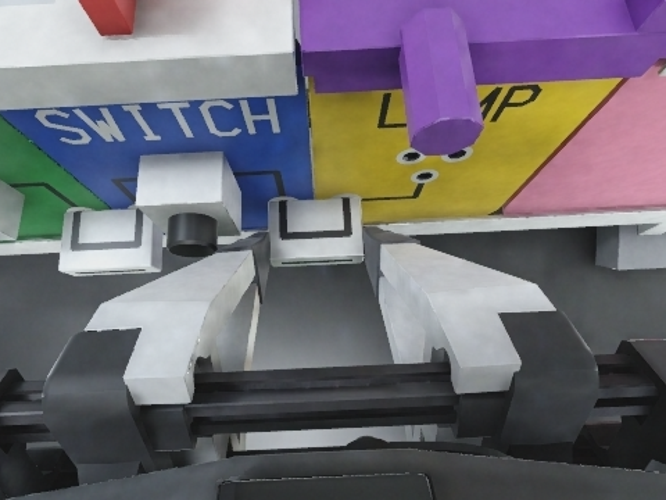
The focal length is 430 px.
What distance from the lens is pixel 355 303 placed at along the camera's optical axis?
0.242 meters

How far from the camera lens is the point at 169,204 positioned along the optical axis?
0.126 m

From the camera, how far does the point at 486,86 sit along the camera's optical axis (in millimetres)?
111

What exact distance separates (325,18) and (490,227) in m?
0.135

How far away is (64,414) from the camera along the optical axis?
0.075m

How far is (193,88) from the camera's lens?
97 mm

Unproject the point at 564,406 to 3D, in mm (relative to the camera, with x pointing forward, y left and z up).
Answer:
(81, -43, -29)

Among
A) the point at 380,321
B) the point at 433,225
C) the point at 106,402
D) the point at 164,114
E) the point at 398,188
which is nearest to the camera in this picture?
the point at 106,402

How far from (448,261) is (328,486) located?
0.073 metres

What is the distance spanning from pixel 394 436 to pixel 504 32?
8.83 inches

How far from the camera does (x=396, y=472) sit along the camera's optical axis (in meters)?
0.056

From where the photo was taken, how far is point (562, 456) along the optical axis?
87mm

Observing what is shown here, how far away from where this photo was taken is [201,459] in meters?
0.095

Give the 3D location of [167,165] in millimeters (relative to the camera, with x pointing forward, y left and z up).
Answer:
(129, 51, 26)

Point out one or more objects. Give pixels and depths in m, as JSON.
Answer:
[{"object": "link", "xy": [328, 221], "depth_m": 0.162}]

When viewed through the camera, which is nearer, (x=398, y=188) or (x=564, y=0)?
(x=564, y=0)

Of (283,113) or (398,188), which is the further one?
(398,188)

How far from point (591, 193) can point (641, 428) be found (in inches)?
4.57
